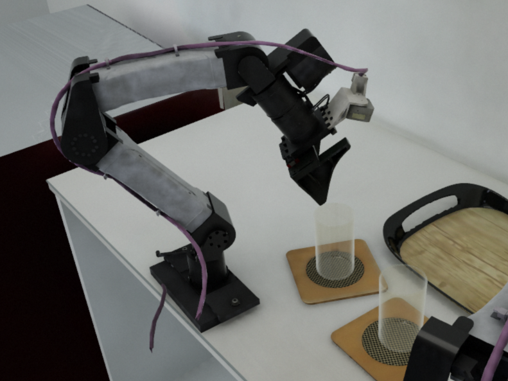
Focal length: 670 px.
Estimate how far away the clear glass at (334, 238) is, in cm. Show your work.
Actual size ≈ 13.2 cm
Opposite edges: (334, 202), (334, 279)
Size in pixels = 279 − 202 = 77 px
Depth = focal length × actual size ÷ size in pixels = 670 × 13.2 ÷ 77 = 114.9 cm
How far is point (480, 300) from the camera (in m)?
1.097
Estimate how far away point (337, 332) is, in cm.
105.6
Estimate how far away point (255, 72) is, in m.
0.944
